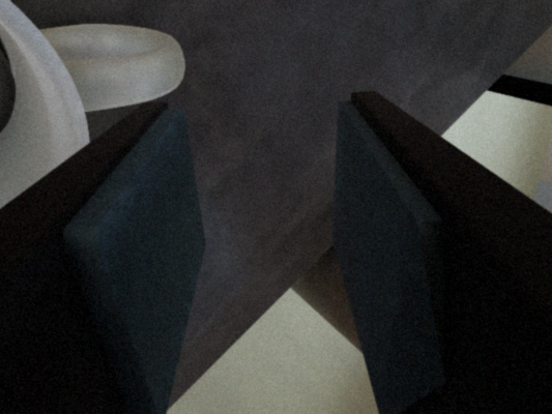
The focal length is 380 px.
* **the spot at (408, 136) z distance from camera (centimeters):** 4.4
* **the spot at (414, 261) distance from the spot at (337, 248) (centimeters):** 4.0
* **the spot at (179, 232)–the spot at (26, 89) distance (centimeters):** 10.1
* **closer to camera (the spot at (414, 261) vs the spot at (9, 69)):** spot at (414, 261)
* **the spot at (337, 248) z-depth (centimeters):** 7.1
